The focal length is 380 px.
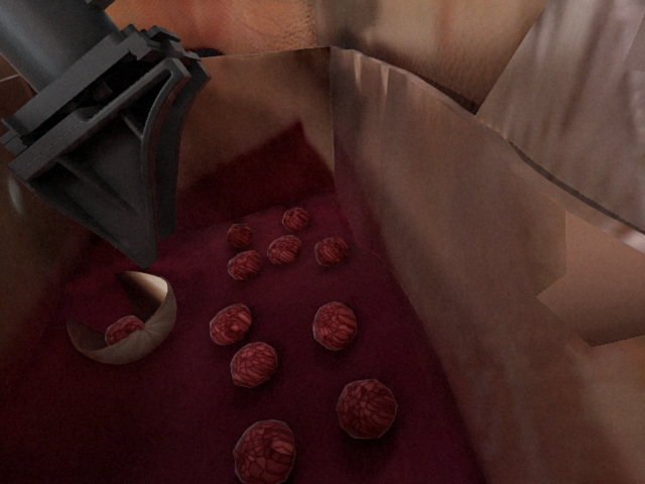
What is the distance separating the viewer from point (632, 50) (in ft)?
0.25

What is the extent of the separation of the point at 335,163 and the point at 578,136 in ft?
1.03

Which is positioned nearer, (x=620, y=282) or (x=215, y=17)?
(x=620, y=282)

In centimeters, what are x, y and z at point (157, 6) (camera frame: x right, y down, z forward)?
(-16.0, -22.8, 36.7)

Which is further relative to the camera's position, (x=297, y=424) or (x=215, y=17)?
(x=215, y=17)

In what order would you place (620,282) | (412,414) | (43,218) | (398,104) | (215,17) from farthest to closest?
(215,17), (43,218), (398,104), (412,414), (620,282)

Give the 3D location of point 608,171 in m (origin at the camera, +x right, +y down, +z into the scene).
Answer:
(0.061, -0.015, 0.080)

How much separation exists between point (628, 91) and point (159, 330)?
27.4 centimetres

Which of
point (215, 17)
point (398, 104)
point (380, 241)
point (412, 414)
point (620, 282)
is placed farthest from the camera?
point (215, 17)

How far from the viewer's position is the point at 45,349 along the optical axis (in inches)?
11.44

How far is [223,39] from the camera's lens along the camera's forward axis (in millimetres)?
397

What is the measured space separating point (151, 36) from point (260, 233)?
209 mm

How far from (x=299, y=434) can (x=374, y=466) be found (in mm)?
40

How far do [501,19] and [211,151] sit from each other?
0.30 metres

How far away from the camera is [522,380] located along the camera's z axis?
0.380ft

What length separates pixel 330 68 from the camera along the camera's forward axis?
0.35 meters

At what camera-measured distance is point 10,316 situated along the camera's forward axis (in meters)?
0.27

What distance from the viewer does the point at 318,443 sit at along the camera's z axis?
18.2cm

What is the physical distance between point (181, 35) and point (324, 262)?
28.5 centimetres

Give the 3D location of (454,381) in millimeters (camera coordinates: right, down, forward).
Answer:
(61, 65, 176)

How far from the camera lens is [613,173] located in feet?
0.26

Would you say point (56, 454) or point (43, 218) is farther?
point (43, 218)

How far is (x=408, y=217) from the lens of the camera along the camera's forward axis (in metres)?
0.21
